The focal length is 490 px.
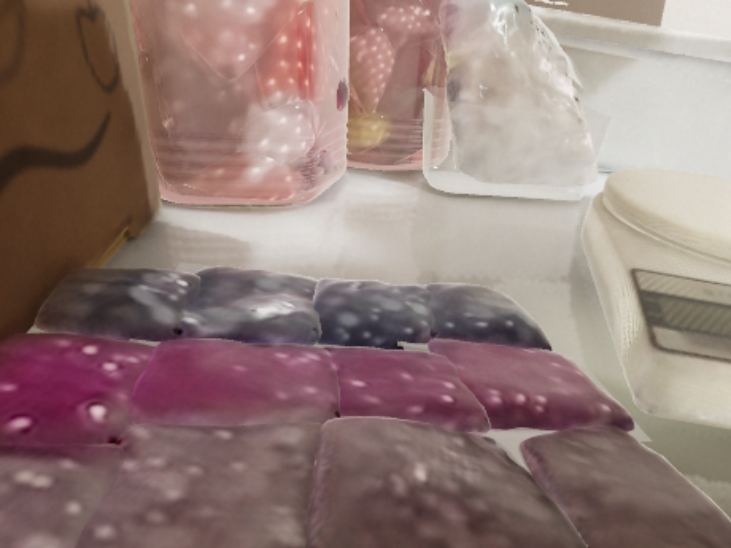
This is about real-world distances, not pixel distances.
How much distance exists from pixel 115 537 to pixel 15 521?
0.017 meters

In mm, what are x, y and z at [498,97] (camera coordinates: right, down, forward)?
(98, -123, 352)

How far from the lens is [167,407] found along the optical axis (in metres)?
0.130

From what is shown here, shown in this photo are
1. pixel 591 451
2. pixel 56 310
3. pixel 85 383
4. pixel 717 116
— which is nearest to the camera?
pixel 591 451

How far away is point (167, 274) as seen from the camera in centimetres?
19.2

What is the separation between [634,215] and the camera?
23.2cm

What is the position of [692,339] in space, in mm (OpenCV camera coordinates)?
(115, 22, 152)

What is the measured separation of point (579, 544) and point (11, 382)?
14.1cm

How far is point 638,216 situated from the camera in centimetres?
23.1

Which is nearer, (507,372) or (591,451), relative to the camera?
(591,451)

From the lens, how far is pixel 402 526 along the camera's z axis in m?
0.098

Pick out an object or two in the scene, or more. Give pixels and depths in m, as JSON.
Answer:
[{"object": "clear stuffed plastic bag", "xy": [499, 94], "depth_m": 0.353}]

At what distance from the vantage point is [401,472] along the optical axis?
10.7 centimetres

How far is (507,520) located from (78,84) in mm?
203

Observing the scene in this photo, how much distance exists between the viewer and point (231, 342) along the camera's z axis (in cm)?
15.7

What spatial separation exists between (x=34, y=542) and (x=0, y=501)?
0.046 ft

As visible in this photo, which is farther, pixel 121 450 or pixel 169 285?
pixel 169 285

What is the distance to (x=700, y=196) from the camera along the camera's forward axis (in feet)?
0.846
